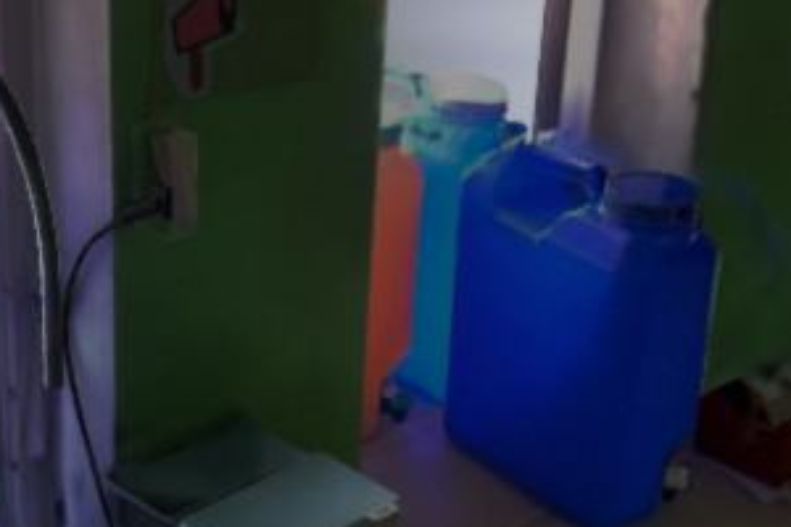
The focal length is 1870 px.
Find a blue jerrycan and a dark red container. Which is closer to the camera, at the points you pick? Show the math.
Blue jerrycan: pixel (584, 325), depth ≈ 212.3 cm
Dark red container: pixel (765, 451), depth ≈ 236.8 cm
Comparison: 212.3 < 236.8
Closer to the camera: blue jerrycan
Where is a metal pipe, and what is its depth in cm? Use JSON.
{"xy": [51, 277], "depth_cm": 118.5}
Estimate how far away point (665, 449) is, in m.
2.22
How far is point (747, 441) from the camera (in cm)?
238.6
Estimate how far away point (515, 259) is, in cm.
218.7
